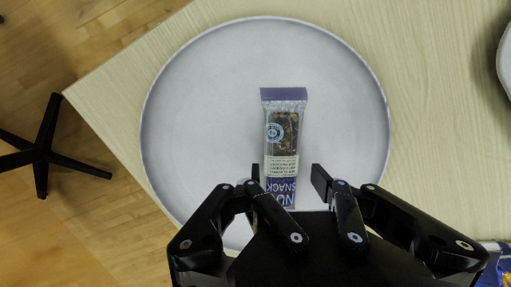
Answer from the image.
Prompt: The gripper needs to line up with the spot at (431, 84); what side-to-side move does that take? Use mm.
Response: I'd say 151 millimeters to the right.

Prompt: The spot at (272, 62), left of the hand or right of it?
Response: Left, as far as I can tell.

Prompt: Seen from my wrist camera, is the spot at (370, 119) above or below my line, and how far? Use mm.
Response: Go 52 millimeters up.

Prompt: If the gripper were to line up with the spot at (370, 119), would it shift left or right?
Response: Right, as far as I can tell.

